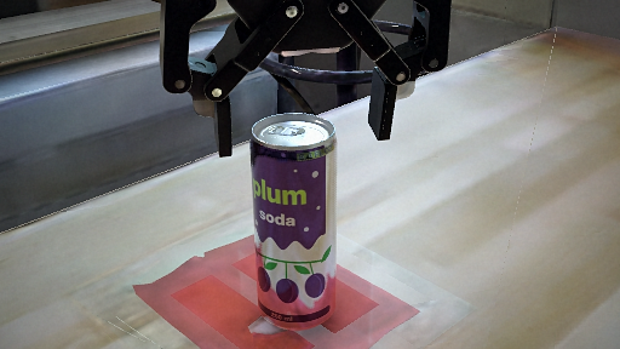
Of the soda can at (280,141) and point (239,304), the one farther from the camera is point (239,304).
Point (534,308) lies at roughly 492 mm from the camera.
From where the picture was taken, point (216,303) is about 496 mm away.
